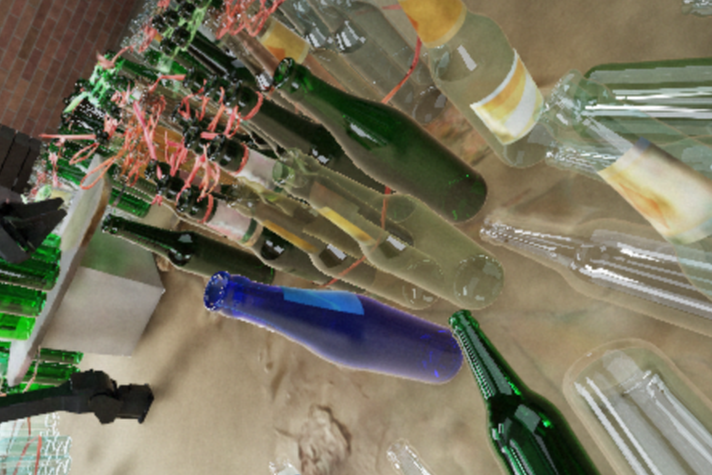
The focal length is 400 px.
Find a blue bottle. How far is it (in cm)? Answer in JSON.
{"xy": [392, 341], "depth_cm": 33.1}
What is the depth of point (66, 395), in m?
0.772
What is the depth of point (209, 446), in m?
0.685
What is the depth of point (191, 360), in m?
0.820
